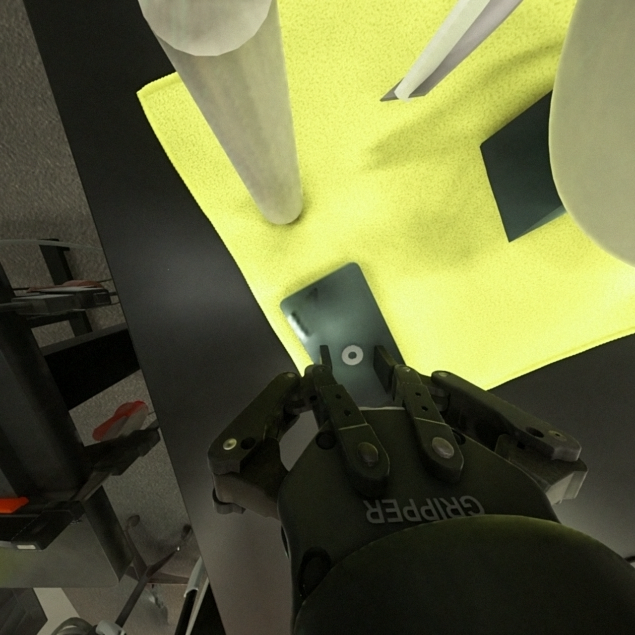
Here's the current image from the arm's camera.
In the gripper's own coordinates, how far up or down is pixel x=318, y=103 from its approach axis? [inches] Tell me briefly. -> Nudge it 7.3 inches up.
For pixel x=230, y=347, what's the left/right correction for the gripper? [inches] Tell me briefly. -> Roughly 4.6 inches left.
hmm, pixel x=318, y=103... left of my hand or right? Tell me briefly. -> Left.
